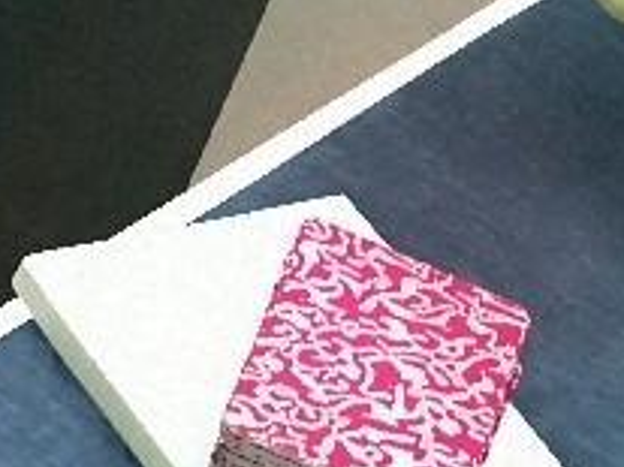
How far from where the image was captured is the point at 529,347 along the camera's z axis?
1244 millimetres

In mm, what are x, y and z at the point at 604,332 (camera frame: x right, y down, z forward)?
(73, 25, 1259)

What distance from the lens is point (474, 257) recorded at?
1264 mm

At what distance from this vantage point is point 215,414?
1.169 meters

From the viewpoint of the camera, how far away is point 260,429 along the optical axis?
1.136 metres

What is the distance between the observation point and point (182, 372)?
3.860 feet

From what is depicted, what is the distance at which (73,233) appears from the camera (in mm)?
1585

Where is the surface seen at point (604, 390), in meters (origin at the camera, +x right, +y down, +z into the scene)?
(0.072, 0.039, 1.242)

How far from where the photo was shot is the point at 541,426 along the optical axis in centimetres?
122.3

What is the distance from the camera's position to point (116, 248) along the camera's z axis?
1.202 m

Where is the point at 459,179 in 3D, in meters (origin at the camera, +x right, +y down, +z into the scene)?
(0.038, -0.014, 1.286)

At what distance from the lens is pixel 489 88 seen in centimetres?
132.0
